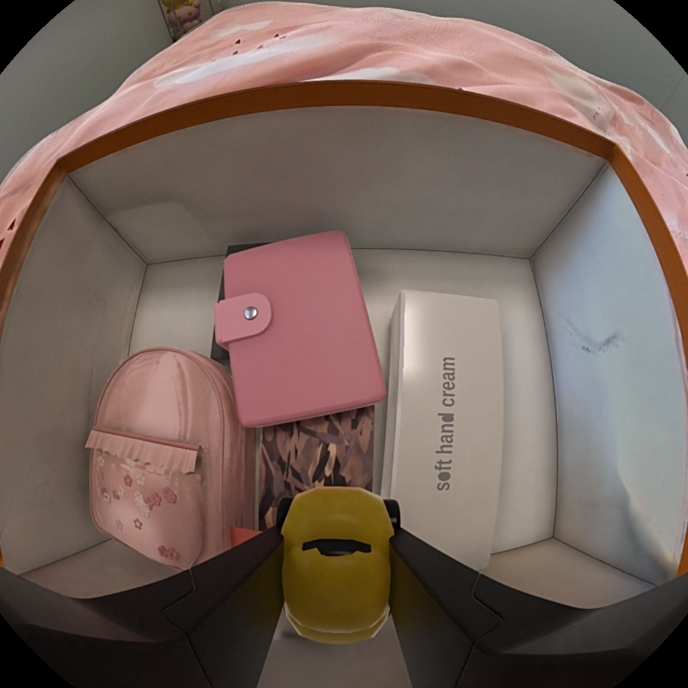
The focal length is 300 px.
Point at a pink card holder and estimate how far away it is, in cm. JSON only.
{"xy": [291, 360], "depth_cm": 13.2}
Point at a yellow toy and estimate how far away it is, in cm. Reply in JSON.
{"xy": [331, 605], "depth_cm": 4.9}
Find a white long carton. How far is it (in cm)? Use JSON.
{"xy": [455, 490], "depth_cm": 11.9}
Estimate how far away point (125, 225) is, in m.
0.145
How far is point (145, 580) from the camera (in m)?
0.092
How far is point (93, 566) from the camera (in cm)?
8.4
